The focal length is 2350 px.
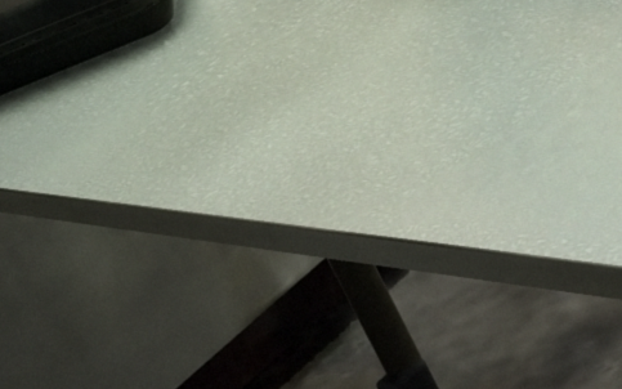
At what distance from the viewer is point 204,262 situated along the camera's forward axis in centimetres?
265.9

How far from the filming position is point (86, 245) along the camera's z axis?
2561mm

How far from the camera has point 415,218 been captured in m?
1.21

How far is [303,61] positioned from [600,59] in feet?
0.82

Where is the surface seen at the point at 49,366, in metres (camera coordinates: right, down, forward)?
(-0.281, 0.185, 2.544)

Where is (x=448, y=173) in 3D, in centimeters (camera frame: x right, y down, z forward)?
(7.3, -1.1, 123.7)

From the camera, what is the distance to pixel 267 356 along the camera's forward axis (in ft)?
9.24

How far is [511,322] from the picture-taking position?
8.686 ft

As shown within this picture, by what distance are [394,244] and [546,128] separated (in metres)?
0.11

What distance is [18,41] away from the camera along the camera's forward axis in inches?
63.81

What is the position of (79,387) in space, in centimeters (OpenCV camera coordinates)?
(-25.2, 20.9, 256.9)

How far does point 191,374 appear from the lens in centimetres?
265.9

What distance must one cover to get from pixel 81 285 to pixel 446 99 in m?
1.29

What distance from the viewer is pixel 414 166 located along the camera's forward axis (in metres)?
1.26

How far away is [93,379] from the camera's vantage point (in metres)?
2.58
